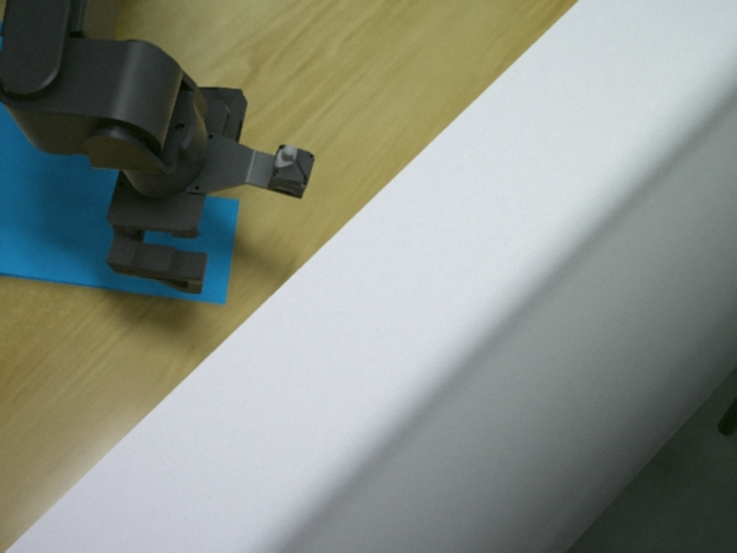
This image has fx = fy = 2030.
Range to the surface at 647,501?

2.23 meters

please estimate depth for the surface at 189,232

1.37 meters

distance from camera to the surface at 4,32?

1.32 meters

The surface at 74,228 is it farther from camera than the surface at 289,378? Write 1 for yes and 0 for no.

1

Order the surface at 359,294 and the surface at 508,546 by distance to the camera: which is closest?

the surface at 359,294

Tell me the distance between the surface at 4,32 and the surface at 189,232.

0.18 meters

